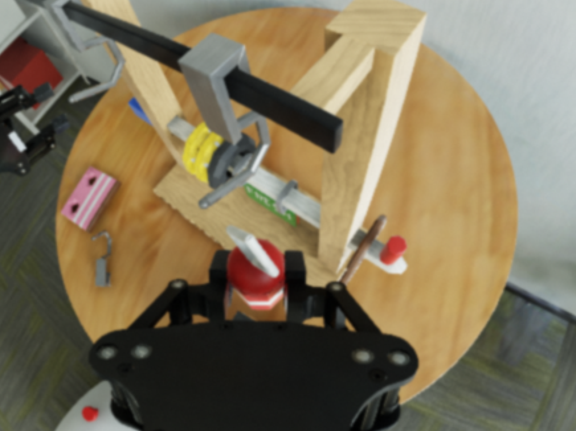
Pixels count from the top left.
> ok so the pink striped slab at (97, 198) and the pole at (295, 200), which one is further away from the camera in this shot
pink striped slab
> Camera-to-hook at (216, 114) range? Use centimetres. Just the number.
8.9
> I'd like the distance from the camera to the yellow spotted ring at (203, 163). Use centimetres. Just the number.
27.3
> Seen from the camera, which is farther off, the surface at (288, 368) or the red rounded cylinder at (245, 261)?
red rounded cylinder at (245, 261)
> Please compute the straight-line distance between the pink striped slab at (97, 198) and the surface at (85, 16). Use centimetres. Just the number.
32.4
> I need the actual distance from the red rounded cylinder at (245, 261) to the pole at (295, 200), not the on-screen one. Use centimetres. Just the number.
14.6
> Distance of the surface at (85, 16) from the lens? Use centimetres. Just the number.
10.0
